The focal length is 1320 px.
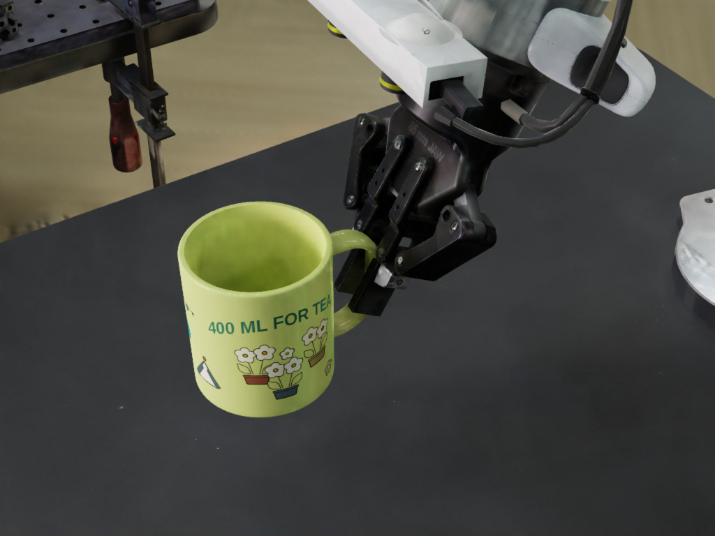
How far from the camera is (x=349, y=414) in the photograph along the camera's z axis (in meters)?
0.876

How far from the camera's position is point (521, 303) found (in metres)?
0.958

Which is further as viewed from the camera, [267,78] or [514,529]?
[267,78]

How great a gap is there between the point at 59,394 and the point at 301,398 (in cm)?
21.0

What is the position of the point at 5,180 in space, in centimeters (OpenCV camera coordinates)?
(-61.1, -15.2, 229.5)

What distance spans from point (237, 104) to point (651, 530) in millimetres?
1784

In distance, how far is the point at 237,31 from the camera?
2679mm

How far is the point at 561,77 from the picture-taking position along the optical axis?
694mm

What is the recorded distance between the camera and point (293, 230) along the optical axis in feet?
2.523

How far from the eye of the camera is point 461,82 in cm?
63.4

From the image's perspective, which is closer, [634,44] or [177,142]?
[177,142]

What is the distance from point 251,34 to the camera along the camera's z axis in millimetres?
2668

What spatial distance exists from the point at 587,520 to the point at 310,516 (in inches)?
6.68

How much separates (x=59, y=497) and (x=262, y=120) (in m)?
1.667

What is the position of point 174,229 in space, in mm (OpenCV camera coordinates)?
(-142, -30, 1024)

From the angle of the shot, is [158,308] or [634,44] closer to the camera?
[158,308]

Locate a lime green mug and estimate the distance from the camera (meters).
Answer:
(253, 296), 0.704 meters

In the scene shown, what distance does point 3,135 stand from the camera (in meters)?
2.399
